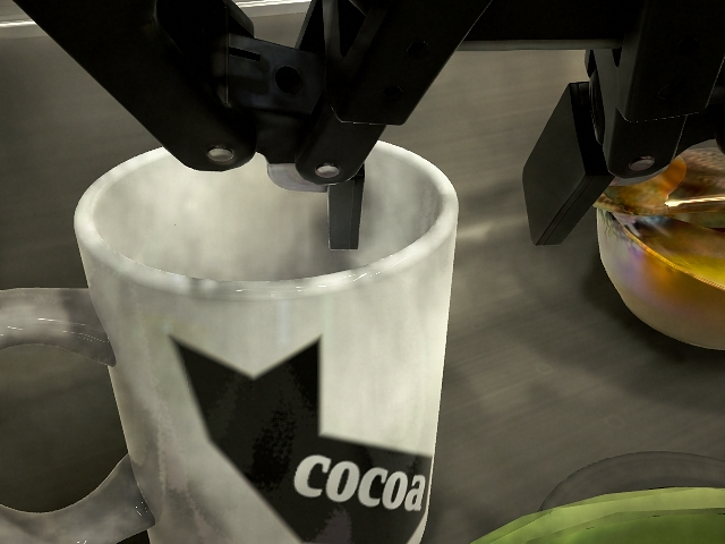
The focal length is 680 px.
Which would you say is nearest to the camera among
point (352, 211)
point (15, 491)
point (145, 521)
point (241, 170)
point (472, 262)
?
point (352, 211)

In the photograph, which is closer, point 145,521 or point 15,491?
point 145,521

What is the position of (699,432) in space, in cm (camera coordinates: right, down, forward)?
(12.0, 5.7, 24.4)

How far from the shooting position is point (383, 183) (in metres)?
0.189

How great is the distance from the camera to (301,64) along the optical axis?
4.73 inches

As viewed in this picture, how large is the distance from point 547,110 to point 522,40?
0.220m

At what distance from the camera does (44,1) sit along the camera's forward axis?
0.080 metres

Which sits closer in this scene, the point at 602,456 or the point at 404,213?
the point at 404,213

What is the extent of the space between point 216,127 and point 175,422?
0.068 m

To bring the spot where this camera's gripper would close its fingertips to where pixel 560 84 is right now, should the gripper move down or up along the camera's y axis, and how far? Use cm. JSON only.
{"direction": "up", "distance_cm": 6.9}

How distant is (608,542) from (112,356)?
104mm

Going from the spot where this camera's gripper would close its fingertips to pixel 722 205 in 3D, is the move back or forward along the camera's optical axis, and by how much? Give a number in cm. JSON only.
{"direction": "forward", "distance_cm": 6.8}

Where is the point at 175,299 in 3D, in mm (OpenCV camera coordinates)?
(-34, 5, 125)

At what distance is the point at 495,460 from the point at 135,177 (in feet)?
0.483

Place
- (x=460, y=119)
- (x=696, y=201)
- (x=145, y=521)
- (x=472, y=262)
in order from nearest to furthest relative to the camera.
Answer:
(x=145, y=521)
(x=696, y=201)
(x=460, y=119)
(x=472, y=262)

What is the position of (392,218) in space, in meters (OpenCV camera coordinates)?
(0.008, -0.015, 0.191)

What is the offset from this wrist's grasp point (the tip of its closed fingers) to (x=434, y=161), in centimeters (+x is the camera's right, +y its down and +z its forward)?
(1.1, -3.2, 11.6)

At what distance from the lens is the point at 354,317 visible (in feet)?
0.429

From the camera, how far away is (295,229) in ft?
0.683

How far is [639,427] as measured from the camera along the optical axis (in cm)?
24.5

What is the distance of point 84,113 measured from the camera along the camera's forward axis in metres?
0.216

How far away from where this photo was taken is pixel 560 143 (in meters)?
0.145

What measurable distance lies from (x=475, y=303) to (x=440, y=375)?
0.141 meters

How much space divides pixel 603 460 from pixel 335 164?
0.163 m

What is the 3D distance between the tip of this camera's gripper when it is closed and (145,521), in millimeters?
107

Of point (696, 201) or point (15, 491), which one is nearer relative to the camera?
point (15, 491)

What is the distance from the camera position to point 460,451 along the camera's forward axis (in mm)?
235
